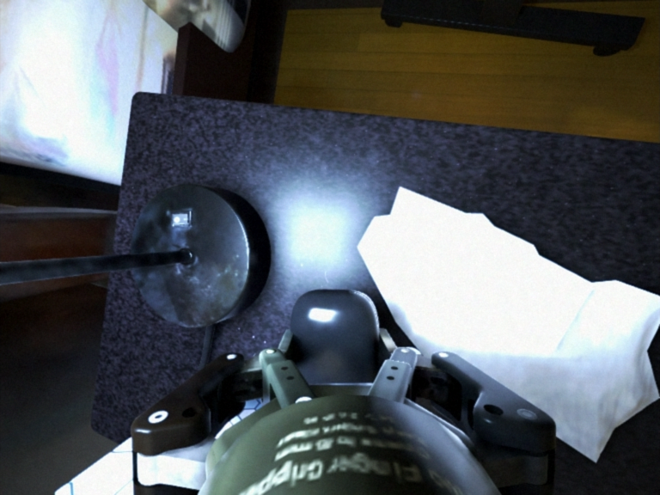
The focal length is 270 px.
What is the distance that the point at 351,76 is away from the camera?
0.87m

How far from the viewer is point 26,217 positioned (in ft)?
1.00

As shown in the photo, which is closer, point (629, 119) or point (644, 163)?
point (644, 163)

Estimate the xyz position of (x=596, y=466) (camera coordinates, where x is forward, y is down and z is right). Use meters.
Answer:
(0.181, 0.145, 0.177)

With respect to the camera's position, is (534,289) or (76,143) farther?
(76,143)

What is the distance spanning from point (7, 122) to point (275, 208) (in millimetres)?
403

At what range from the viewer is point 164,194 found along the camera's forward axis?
0.737 feet

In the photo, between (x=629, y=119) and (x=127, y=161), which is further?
(x=629, y=119)

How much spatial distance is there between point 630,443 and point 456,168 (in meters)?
0.21

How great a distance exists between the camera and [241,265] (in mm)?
208

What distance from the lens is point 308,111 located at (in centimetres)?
22.3

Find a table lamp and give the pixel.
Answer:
(199,262)

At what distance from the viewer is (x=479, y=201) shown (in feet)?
0.63

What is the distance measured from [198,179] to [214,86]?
0.42m

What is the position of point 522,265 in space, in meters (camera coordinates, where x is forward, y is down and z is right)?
(0.175, 0.012, 0.124)

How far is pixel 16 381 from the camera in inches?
19.94

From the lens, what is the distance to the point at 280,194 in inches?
9.15

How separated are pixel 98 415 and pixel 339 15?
3.680ft
